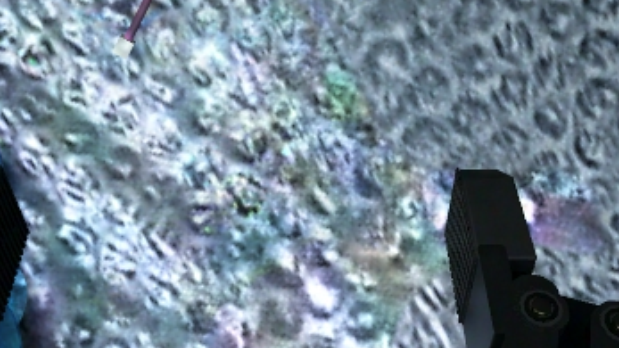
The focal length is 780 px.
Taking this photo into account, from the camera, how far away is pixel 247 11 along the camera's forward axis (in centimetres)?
21.2

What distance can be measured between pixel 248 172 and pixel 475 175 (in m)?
0.103

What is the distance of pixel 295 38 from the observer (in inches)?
8.37

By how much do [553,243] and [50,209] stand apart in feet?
0.457

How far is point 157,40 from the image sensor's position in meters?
0.213

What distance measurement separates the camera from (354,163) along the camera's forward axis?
8.49 inches

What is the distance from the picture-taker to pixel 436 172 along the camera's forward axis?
21.6 centimetres

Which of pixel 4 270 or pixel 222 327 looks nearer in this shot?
pixel 4 270

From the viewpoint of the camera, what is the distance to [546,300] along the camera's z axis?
10.5 cm

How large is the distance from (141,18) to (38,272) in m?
0.076

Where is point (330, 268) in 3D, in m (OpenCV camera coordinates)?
(0.006, 0.026, 0.218)

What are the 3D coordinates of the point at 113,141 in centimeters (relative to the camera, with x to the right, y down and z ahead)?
(-5.4, -0.9, 21.5)

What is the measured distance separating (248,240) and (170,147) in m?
0.033

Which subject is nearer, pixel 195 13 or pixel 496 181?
pixel 496 181

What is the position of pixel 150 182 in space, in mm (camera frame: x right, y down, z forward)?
(-44, 2, 216)

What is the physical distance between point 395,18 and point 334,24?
1.7 centimetres

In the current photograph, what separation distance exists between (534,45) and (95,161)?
0.124 metres

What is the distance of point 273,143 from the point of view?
215mm

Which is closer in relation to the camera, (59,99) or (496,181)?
(496,181)

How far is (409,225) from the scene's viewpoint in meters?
0.217

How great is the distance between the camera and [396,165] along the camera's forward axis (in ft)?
0.707
